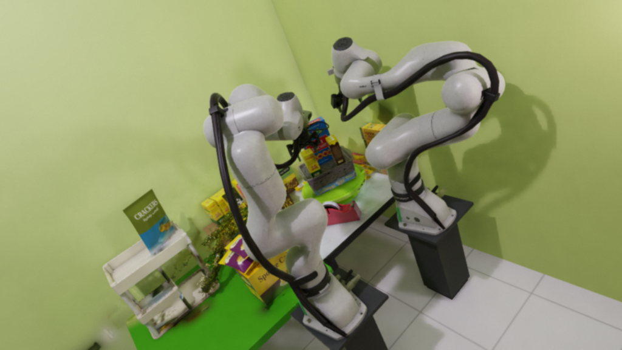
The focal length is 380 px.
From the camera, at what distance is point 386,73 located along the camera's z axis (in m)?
1.16

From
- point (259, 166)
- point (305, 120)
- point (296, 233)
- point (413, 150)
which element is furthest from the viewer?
point (305, 120)

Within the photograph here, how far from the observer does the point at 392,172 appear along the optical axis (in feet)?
4.37

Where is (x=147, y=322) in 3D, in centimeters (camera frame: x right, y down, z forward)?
(-62.2, 56.0, 142.7)

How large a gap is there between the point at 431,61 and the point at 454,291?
0.97 meters

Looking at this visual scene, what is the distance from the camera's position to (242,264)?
1.35m

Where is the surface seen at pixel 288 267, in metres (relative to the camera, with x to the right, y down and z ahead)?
(-0.068, 0.274, 1.120)

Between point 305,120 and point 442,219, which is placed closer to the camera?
point 442,219

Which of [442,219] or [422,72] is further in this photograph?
[442,219]

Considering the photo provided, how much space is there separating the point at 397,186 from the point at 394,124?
224 mm

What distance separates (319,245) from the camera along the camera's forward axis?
1.10 meters

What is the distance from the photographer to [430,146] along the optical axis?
1099 mm

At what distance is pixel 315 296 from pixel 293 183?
902 millimetres

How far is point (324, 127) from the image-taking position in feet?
5.54

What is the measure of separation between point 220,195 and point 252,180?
834 millimetres

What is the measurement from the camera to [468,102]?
966mm

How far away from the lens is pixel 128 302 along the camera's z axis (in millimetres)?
1397
